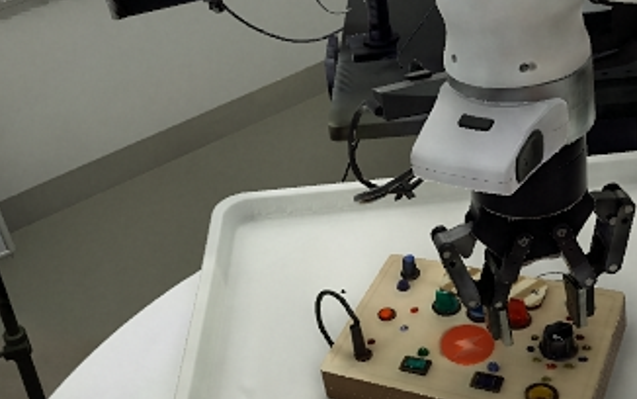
the spot at pixel (x=223, y=112) camera depth (centimetres) ... 265
the spot at pixel (x=163, y=233) camera depth (centimetres) ... 233
the spot at pixel (x=436, y=53) camera depth (centimetres) ... 122
the spot at pixel (x=231, y=30) camera depth (centimetres) ... 256
the spot at pixel (x=606, y=102) camera depth (centimetres) ... 106
the spot at pixel (x=30, y=40) camera depth (centimetres) ... 226
